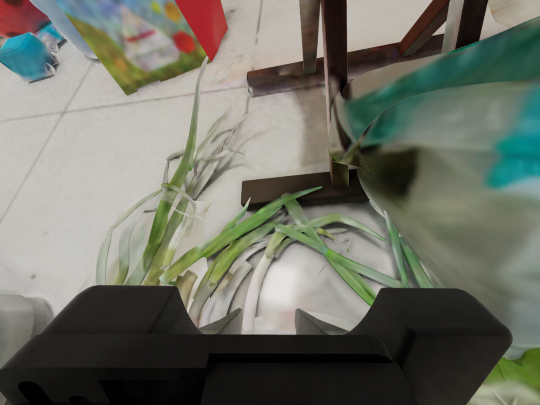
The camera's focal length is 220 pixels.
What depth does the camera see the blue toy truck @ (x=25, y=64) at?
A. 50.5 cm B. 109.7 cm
A. 50.5 cm

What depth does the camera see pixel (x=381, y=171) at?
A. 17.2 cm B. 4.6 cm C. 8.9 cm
A. 17.2 cm

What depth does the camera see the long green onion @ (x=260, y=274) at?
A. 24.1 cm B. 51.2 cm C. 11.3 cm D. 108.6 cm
A. 24.1 cm

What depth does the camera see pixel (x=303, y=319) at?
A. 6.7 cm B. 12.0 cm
B. 12.0 cm

